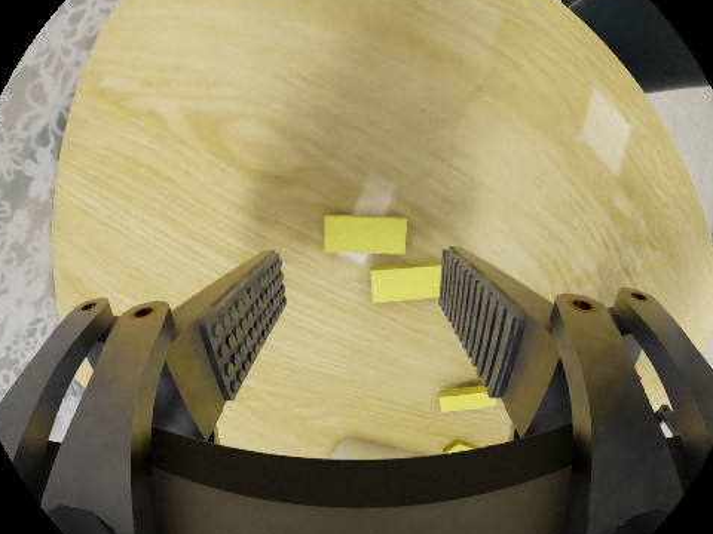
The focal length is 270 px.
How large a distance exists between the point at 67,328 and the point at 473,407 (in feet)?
0.767

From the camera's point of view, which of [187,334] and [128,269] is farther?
[128,269]

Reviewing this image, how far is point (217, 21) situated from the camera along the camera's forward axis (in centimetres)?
11.2

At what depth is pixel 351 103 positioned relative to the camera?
133mm

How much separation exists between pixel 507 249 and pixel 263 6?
224 millimetres

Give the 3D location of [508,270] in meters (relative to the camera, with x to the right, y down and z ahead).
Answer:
(0.100, 0.002, 0.161)

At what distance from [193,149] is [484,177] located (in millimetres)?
180

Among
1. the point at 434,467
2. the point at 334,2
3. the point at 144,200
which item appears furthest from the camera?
the point at 144,200

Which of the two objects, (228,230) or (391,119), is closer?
(391,119)

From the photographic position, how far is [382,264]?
0.162m

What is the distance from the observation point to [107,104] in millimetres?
125

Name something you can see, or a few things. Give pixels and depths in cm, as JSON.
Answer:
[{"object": "yellow block", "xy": [372, 236], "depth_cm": 14.9}]

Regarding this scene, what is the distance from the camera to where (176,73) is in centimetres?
12.3

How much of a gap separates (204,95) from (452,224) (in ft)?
0.573

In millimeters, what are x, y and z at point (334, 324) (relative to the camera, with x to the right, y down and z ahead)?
(-14, 37, 175)

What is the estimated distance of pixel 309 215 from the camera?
0.154 metres

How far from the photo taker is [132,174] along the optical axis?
0.144 metres

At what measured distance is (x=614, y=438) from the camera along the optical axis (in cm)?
1.2
